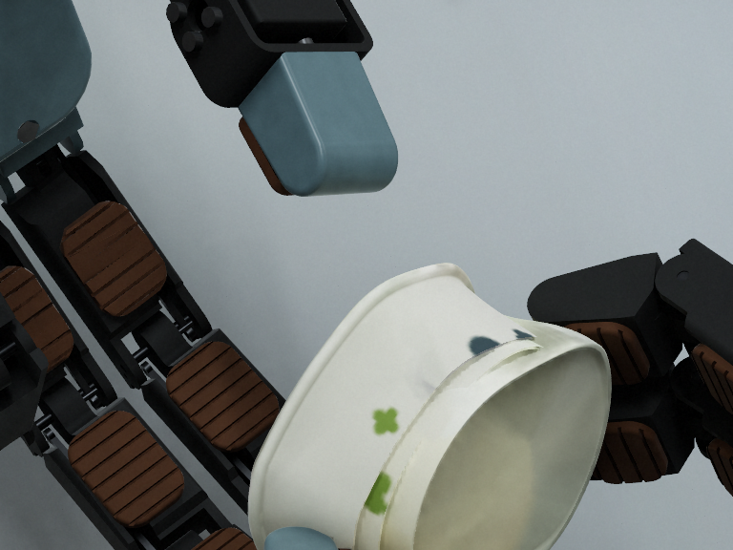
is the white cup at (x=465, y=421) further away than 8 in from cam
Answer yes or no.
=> yes
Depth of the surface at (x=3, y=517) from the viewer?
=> 26.4 in
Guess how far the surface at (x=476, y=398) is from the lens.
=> 18.6 in
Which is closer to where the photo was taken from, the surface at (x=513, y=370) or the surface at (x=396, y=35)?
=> the surface at (x=513, y=370)
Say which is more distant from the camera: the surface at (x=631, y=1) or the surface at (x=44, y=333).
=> the surface at (x=631, y=1)
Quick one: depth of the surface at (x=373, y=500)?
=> 18.7 in
